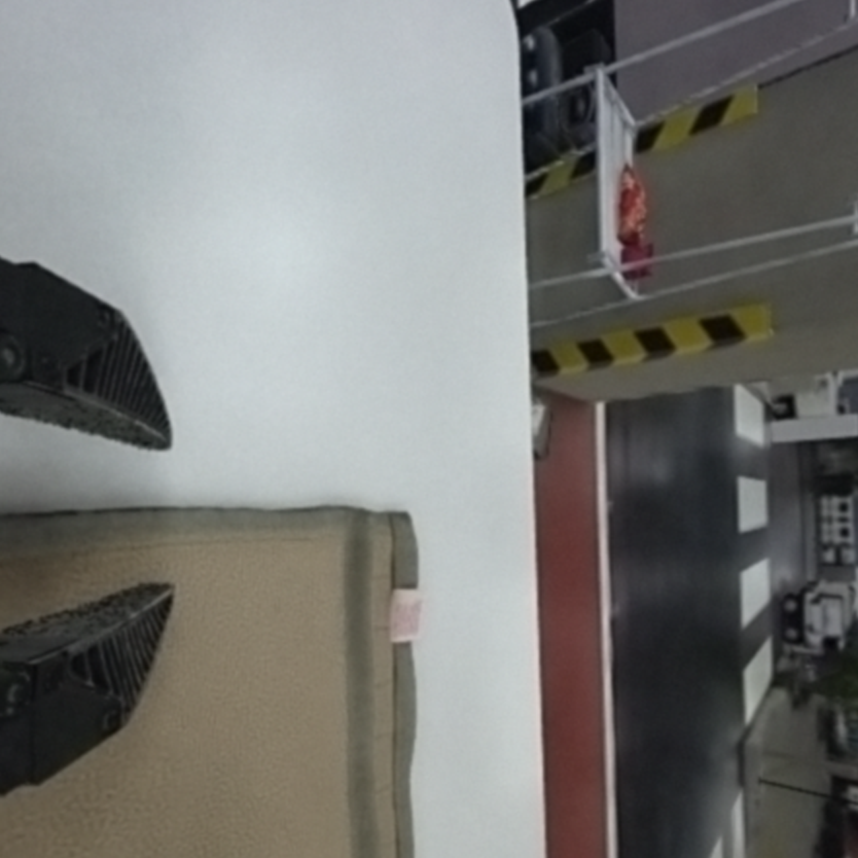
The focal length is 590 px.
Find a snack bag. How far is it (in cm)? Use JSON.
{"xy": [637, 211], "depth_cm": 167.1}
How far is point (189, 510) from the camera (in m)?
0.23
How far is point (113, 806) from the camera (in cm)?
19.8
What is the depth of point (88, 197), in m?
0.21
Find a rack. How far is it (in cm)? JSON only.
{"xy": [621, 150], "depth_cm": 171.9}
